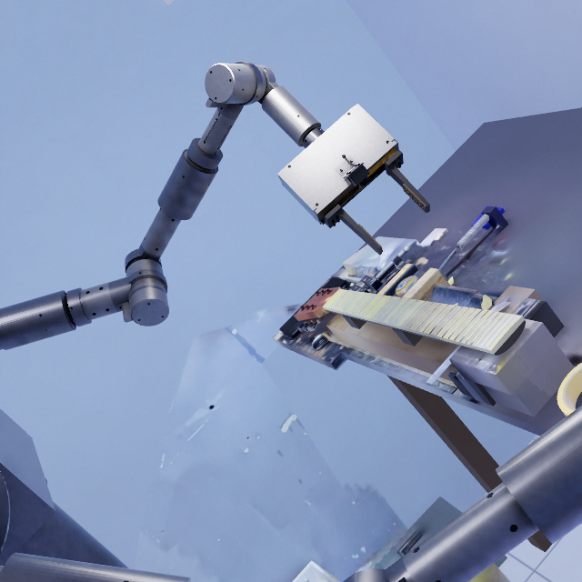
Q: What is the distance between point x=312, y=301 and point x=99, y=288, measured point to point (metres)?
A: 0.43m.
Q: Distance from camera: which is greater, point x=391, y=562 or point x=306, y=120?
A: Point x=391, y=562.
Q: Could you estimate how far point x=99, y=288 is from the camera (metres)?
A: 1.31m.
